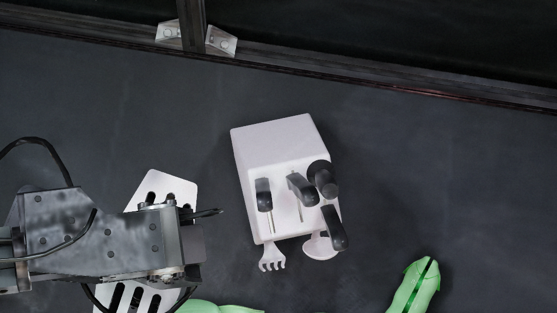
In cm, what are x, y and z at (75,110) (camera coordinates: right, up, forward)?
(-18.8, 4.3, 159.6)

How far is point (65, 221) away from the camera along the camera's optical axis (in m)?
1.207

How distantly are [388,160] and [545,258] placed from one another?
0.169 metres

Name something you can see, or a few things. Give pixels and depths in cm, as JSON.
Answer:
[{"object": "toy knife", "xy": [331, 228], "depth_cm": 142.1}, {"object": "toy fork", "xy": [272, 256], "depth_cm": 148.4}, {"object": "black handled knife", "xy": [266, 200], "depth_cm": 139.0}]

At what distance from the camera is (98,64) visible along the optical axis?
1.609m

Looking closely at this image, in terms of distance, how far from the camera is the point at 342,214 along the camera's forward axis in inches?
61.81

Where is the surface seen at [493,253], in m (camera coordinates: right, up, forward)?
(0.195, -0.088, 1.561)

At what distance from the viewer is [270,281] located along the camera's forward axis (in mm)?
1552

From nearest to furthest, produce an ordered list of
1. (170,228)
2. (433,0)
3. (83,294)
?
(170,228), (433,0), (83,294)

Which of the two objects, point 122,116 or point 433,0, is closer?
point 433,0

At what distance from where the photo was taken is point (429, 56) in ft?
5.165

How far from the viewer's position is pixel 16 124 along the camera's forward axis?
159.2 centimetres

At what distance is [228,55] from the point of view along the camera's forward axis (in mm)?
1588

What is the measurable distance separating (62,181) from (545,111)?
1.474ft

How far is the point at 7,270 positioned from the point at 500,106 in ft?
1.878

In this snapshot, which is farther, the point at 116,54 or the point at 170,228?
the point at 116,54

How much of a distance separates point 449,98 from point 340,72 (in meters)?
0.104

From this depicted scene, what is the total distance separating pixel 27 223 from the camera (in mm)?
1205
